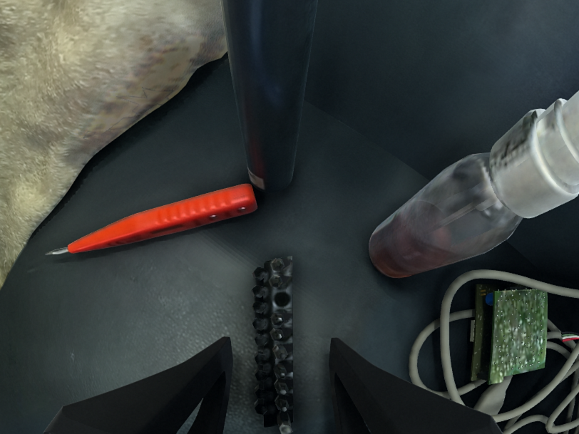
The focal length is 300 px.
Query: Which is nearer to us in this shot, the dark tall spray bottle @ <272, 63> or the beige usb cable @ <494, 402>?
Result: It's the dark tall spray bottle.
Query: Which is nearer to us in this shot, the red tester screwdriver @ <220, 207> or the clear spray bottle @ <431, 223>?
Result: It's the clear spray bottle.
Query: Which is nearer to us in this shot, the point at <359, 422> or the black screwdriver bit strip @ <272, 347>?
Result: It's the point at <359, 422>.
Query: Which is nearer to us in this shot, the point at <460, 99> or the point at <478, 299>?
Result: It's the point at <460, 99>.
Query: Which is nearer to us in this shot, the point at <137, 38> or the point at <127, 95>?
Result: It's the point at <137, 38>.
